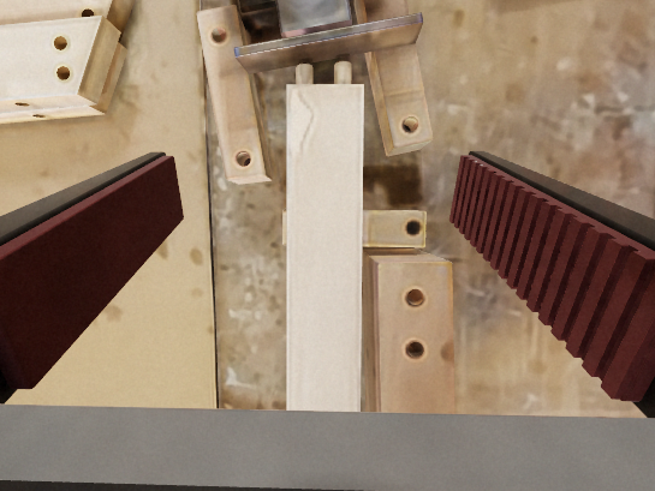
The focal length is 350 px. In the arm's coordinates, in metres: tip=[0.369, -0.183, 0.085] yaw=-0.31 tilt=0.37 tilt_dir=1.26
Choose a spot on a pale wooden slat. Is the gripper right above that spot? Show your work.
Pale wooden slat: at (328, 243)
Going straight down, the gripper lands at: (314, 189)
Gap right in the image: about 0.009 m
Gap up in the image: about -0.030 m
Image right, in the arm's axes = (cos(yaw), sin(yaw)) = (cos(-0.31), sin(-0.31)) = (0.952, -0.305)
Image up, in the arm's axes = (-sin(yaw), cos(yaw)) = (0.305, 0.952)
Move = gap right * image right + gap up * image up = 0.009 * (0.952, -0.305) + (-0.030) * (0.305, 0.952) = (-0.001, -0.031) m
Goal = tip + move = (0.369, -0.183) + (-0.001, -0.031) = (0.368, -0.214) m
Distance to move = sqrt((-0.001)^2 + (-0.031)^2) = 0.031 m
Lined up (within 0.02 m)? 0.031 >= 0.02, so no
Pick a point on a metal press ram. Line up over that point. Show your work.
Metal press ram: at (299, 4)
Going straight down, the gripper lands at: (314, 189)
Gap right in the image: about -0.007 m
Gap up in the image: about 0.095 m
Image right, in the arm's axes = (cos(yaw), sin(yaw)) = (cos(-0.31), sin(-0.31)) = (0.952, -0.305)
Image up, in the arm's axes = (-sin(yaw), cos(yaw)) = (0.305, 0.952)
Move = gap right * image right + gap up * image up = -0.007 * (0.952, -0.305) + 0.095 * (0.305, 0.952) = (0.022, 0.093) m
Goal = tip + move = (0.369, -0.183) + (0.022, 0.093) = (0.391, -0.090) m
Distance to move = sqrt(0.022^2 + 0.093^2) = 0.096 m
Lined up before the move (within 0.02 m)? 0.096 >= 0.02, so no
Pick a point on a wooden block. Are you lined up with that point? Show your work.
Wooden block: at (394, 100)
Going straight down, the gripper lands at: (314, 189)
Gap right in the image: about 0.049 m
Gap up in the image: about 0.057 m
Image right, in the arm's axes = (cos(yaw), sin(yaw)) = (cos(-0.31), sin(-0.31)) = (0.952, -0.305)
Image up, in the arm's axes = (-sin(yaw), cos(yaw)) = (0.305, 0.952)
Move = gap right * image right + gap up * image up = 0.049 * (0.952, -0.305) + 0.057 * (0.305, 0.952) = (0.064, 0.039) m
Goal = tip + move = (0.369, -0.183) + (0.064, 0.039) = (0.433, -0.144) m
Distance to move = sqrt(0.064^2 + 0.039^2) = 0.075 m
Lined up (within 0.02 m)? 0.075 >= 0.02, so no
